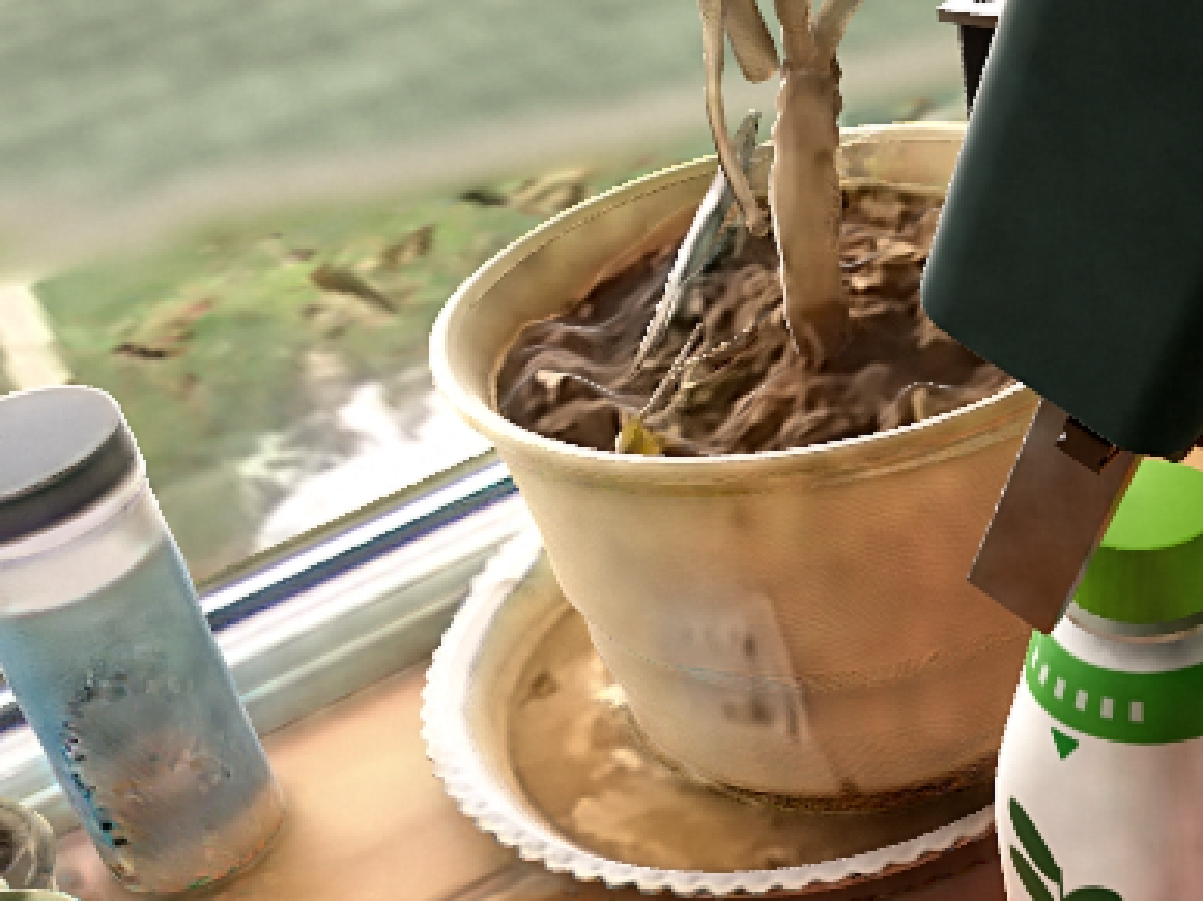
what is distance between the white saucer at pixel (517, 681) and the blue water bottle at pixel (138, 740)
(in cm) No need to be exact. Number only.
13
How wide should I open the fingers to get around the blue water bottle at pixel (138, 740) (cm)? No need to be exact. Number only.
6
What depth does the camera see the white saucer at pixel (517, 681) at (cm)? No need to be exact. Number only.
63
